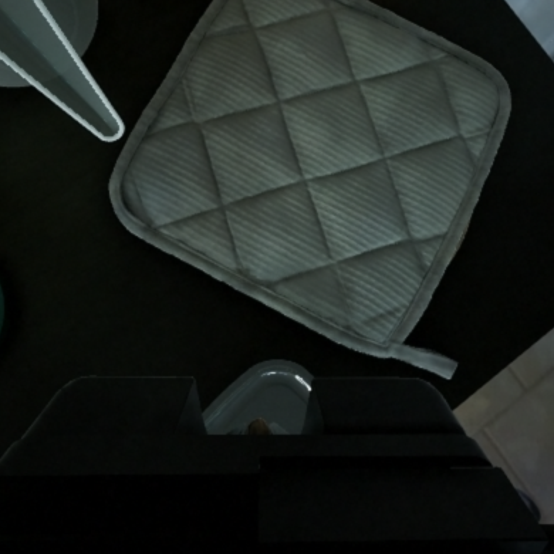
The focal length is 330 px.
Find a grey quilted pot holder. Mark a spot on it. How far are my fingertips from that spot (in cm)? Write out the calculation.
Where the fingertips would meet: at (257, 430), depth ~ 15.2 cm
Grey quilted pot holder: at (318, 83), depth ~ 20.8 cm
Ahead = object depth - fingertip depth = 20.8 - 15.2 = 5.6 cm
Right of the fingertips ~ 3.5 cm
Down from the fingertips ~ -19.3 cm
Straight-line distance = sqrt(ahead**2 + right**2 + down**2) = sqrt(5.6**2 + 3.5**2 + (-19.3)**2) = 20.4 cm
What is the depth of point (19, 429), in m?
0.20
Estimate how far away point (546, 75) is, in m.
0.24
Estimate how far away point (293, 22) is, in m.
0.21
